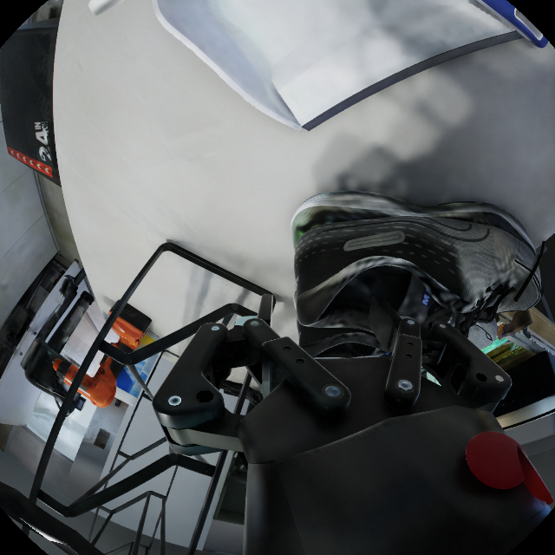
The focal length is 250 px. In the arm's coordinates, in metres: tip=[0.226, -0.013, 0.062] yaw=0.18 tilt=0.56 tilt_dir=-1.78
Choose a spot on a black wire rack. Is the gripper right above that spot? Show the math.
Black wire rack: pixel (129, 362)
Going straight down, the gripper lands at: (324, 281)
Offset right in the image: about -0.177 m
Offset up in the image: about -0.089 m
Image right, in the arm's axes = (cos(yaw), sin(yaw)) = (cos(0.18), sin(0.18)) = (0.984, 0.179)
Image up, in the arm's axes = (-sin(yaw), cos(yaw)) = (-0.179, 0.984)
Move = offset right * image right + offset up * image up = -0.177 * (0.984, 0.179) + (-0.089) * (-0.179, 0.984) = (-0.158, -0.119) m
Target = tip + move = (0.226, -0.013) + (-0.158, -0.119) = (0.068, -0.132) m
Distance to move = sqrt((-0.158)^2 + (-0.119)^2) = 0.198 m
Lined up (within 0.02 m)? 0.198 >= 0.02, so no
